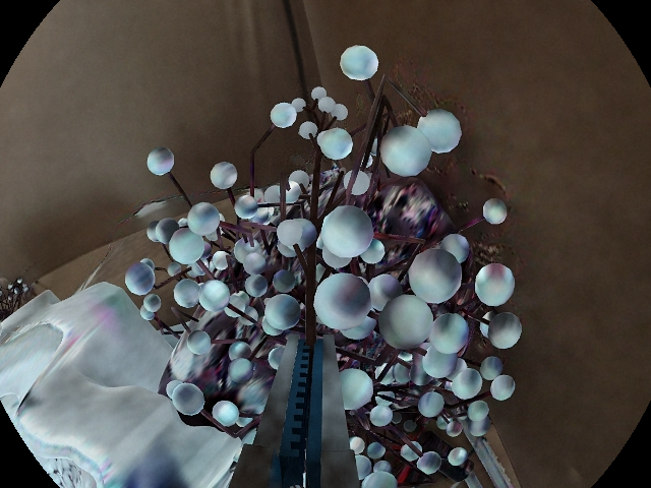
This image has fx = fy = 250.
Q: What's the camera's distance to the dark branch near x=308, y=131?
A: 136 millimeters
Q: Where along the depth axis is the spot at x=287, y=318, counting from the camera?
A: 77 millimeters
Q: What's nearer the camera in this picture, the spot at x=489, y=377 or the spot at x=430, y=130?
A: the spot at x=430, y=130
Q: Estimate how far from the lens the spot at x=455, y=306 is.
A: 72 millimeters
Q: What's the camera's distance to the spot at x=158, y=401?
A: 92 millimeters
